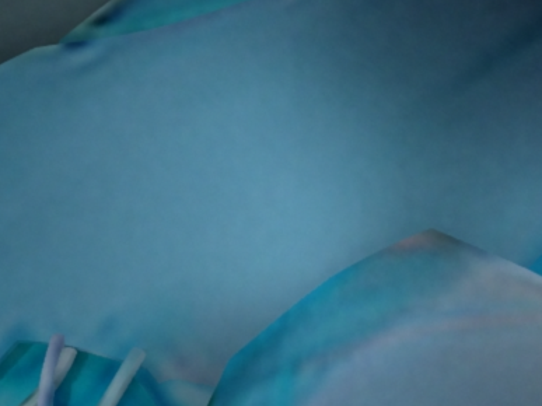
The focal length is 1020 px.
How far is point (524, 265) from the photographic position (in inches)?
7.46

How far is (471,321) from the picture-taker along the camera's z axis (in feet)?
0.401

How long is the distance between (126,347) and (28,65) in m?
0.064

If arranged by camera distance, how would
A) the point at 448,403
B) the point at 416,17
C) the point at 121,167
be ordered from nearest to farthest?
the point at 448,403
the point at 121,167
the point at 416,17

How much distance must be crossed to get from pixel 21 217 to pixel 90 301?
0.022m

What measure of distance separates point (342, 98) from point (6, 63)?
2.68 inches

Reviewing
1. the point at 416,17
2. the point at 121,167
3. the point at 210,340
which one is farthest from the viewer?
the point at 416,17

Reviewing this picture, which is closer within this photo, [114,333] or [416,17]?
[114,333]

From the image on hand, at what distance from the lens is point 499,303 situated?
0.124m

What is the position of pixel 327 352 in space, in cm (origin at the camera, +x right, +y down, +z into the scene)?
(0.7, 1.8, 12.1)

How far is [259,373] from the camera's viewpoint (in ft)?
0.398

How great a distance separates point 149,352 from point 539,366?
8.2cm

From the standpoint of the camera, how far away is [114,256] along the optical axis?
0.624 ft

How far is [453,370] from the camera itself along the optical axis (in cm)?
11.7

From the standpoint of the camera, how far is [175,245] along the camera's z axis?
0.631 ft

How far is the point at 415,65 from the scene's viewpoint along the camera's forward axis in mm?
219

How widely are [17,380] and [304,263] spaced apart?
0.056 meters

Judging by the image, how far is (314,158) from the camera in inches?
8.08

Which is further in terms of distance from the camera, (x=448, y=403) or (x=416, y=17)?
(x=416, y=17)

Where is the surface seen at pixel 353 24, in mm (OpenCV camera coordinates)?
(18, -39, 226)

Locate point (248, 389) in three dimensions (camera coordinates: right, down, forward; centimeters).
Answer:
(-0.3, 2.2, 12.0)

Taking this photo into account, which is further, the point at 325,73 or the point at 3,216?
the point at 325,73
